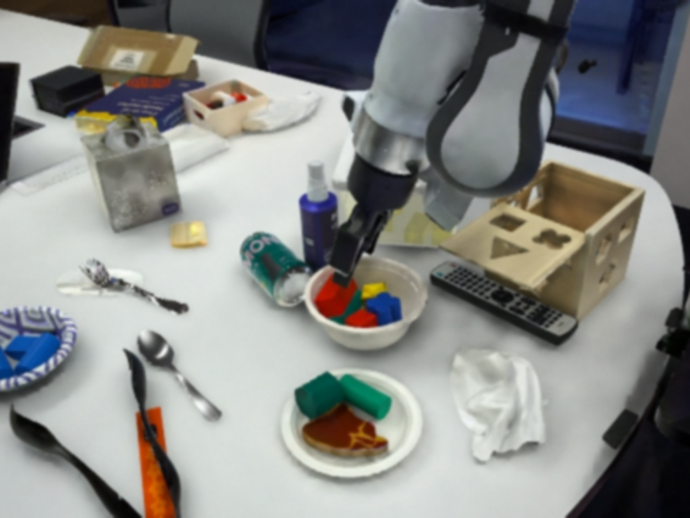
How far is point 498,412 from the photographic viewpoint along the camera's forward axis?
73.5 cm

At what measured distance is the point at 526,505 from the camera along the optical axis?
0.668 m

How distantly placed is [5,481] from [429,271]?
59.3 centimetres

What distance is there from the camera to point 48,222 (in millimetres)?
1146

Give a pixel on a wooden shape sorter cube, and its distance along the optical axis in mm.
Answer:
(562,217), 975 mm

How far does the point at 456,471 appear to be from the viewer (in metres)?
0.704

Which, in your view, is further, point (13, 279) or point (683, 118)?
point (683, 118)

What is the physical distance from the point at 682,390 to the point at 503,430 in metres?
0.197

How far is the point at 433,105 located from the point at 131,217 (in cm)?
62.9

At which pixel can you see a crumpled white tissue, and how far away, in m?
(480, 376), 0.800 m

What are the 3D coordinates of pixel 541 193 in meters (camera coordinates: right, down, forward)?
(0.277, -0.092, 0.970)

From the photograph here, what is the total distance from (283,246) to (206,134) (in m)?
0.501

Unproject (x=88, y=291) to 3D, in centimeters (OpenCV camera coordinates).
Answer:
(-36.9, 4.7, 97.9)

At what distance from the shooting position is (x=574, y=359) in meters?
0.832

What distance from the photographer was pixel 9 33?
6.819ft

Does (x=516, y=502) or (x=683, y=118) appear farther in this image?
(x=683, y=118)

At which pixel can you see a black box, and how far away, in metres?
(53, 88), 1.479 metres

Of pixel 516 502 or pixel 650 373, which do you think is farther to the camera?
pixel 650 373

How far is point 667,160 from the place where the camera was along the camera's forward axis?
226.7 centimetres

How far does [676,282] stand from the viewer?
0.946 metres
